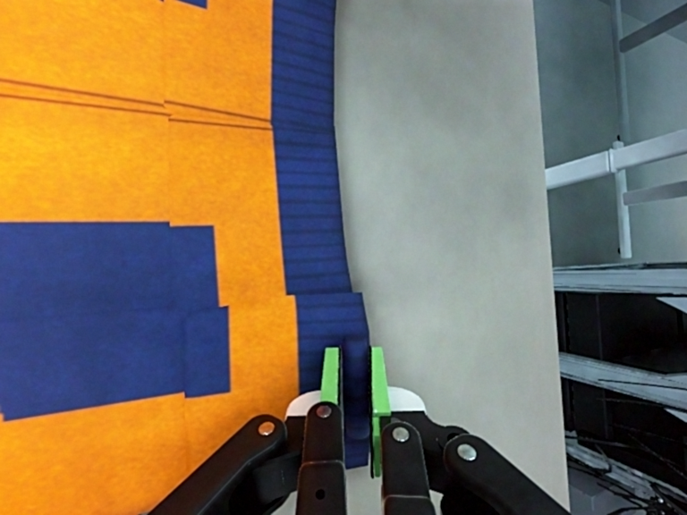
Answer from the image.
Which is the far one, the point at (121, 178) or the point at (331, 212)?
the point at (331, 212)
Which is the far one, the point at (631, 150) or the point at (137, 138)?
the point at (631, 150)
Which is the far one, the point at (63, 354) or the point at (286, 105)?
the point at (286, 105)
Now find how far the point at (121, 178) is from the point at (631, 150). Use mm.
1306 millimeters
